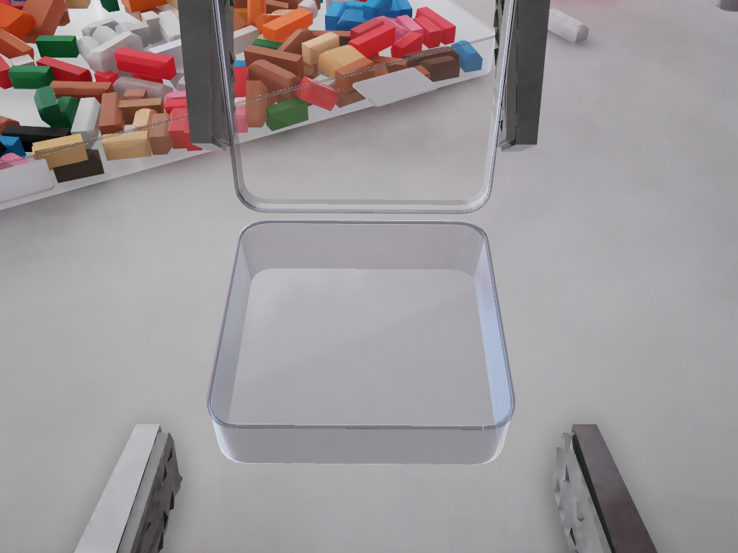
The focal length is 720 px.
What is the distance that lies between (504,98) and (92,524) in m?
0.112

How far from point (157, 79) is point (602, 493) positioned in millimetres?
213

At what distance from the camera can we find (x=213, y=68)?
5.88 inches

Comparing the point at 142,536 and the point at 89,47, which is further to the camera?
the point at 89,47

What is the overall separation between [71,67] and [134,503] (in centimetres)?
19.8

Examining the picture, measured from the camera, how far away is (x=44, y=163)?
21.3cm

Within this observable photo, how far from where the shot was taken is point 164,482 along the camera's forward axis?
12.9 cm

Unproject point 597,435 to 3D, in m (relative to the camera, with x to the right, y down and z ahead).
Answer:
(0.041, 0.029, 0.131)

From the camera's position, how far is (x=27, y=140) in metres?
0.233

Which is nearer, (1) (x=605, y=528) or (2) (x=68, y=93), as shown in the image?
(1) (x=605, y=528)

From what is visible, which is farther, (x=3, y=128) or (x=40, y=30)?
(x=40, y=30)

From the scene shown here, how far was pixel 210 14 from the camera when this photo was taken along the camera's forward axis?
0.487 feet

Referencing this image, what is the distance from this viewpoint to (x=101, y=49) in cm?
26.1

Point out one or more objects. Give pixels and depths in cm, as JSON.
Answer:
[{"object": "small clear plastic box", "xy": [414, 326], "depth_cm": 15.9}]

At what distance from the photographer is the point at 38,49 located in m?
0.282

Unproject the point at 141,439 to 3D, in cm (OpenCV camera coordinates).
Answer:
(-4.1, 2.9, 13.1)

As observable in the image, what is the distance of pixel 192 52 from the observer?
0.488 ft
